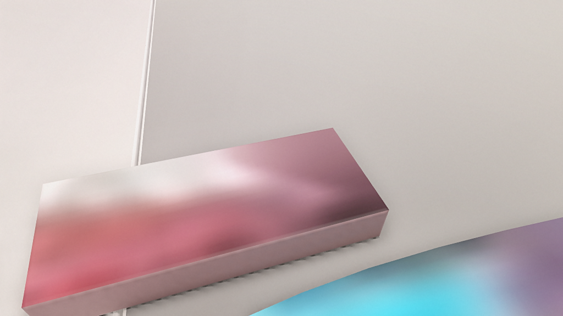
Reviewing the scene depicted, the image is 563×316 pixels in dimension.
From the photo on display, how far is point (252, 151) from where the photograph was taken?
12.7 centimetres

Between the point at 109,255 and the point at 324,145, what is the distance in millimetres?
75

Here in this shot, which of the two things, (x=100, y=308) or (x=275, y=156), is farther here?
(x=275, y=156)

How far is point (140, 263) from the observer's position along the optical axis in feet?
0.310

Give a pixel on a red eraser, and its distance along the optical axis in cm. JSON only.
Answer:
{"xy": [143, 235], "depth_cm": 10.1}

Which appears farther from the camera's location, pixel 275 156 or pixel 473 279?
pixel 275 156

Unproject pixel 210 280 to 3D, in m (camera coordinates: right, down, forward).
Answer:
(-0.020, 0.034, 0.104)

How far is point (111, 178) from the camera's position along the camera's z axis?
0.116 meters

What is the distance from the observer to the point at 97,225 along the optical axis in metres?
0.103

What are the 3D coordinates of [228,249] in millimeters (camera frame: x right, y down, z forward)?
(-14, 25, 98)

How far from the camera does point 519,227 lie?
118mm

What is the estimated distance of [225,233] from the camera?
0.102 meters

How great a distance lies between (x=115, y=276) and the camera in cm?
9.2

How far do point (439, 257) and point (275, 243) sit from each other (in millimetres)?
50

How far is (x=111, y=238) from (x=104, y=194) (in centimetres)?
1.7

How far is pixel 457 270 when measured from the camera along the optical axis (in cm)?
10.6

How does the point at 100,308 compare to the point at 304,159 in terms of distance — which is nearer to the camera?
the point at 100,308
